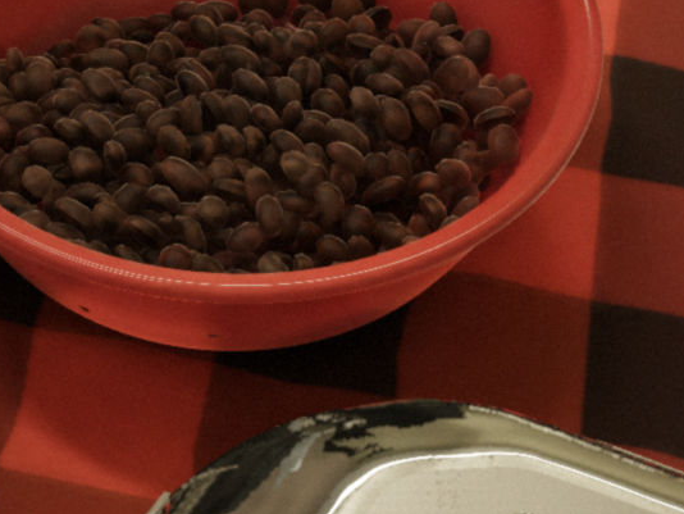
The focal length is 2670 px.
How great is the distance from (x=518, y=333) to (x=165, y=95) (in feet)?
0.324

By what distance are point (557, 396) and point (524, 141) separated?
58 mm

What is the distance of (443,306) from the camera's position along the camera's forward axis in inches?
23.85

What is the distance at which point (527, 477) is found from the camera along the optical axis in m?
0.336

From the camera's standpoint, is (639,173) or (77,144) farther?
(639,173)

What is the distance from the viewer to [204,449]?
0.574 m

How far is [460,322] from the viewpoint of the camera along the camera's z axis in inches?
23.74

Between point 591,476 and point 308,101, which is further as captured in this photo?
point 308,101

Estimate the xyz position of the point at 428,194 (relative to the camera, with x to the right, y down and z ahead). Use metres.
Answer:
(0.019, -0.014, 0.585)

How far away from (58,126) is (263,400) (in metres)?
0.078

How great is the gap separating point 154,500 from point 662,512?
24.4cm

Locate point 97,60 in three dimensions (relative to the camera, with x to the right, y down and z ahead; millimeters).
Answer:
(-57, -46, 622)

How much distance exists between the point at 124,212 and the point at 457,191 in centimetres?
7.3

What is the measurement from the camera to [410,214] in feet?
1.982

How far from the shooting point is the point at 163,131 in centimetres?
59.4

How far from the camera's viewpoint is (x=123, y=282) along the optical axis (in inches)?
20.95

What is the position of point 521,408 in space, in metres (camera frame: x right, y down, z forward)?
(0.040, 0.033, 0.587)

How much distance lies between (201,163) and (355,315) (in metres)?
0.055

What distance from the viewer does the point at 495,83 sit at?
0.616m

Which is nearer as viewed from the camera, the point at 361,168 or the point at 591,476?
the point at 591,476

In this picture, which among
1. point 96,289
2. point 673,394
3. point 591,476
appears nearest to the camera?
point 591,476

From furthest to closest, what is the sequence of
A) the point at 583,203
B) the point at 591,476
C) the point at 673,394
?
the point at 583,203 → the point at 673,394 → the point at 591,476

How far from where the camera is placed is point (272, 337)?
56.7 centimetres
